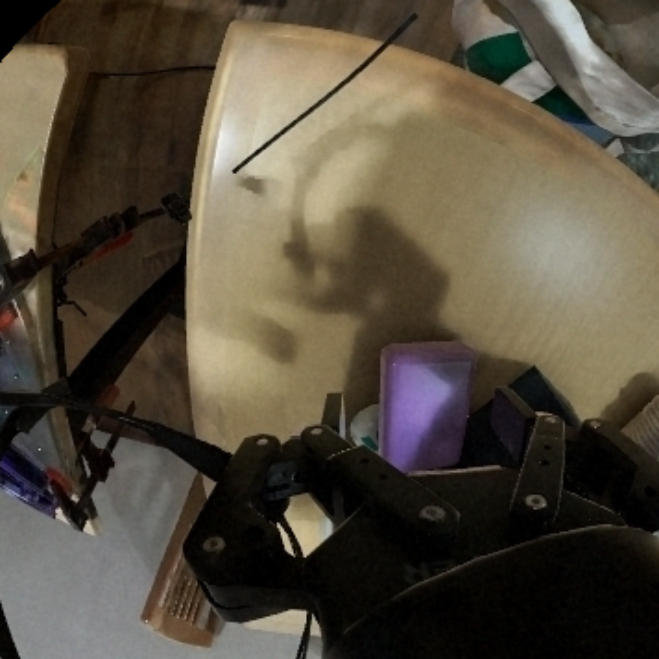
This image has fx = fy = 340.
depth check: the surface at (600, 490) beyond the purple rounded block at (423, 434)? No.
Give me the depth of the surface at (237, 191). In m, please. 0.145 m.
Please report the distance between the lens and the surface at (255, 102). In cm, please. 12.3 cm.
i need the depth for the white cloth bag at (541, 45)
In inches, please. 6.4 in.
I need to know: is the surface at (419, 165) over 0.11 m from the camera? Yes.
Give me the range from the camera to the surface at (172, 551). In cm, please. 59.0 cm.
